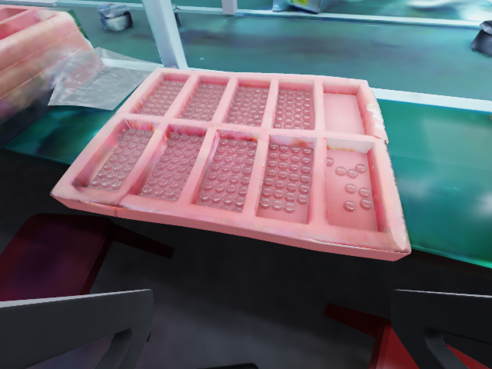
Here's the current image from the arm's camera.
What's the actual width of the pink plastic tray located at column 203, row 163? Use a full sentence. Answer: Side to side, the width of the pink plastic tray located at column 203, row 163 is about 41.4 cm.
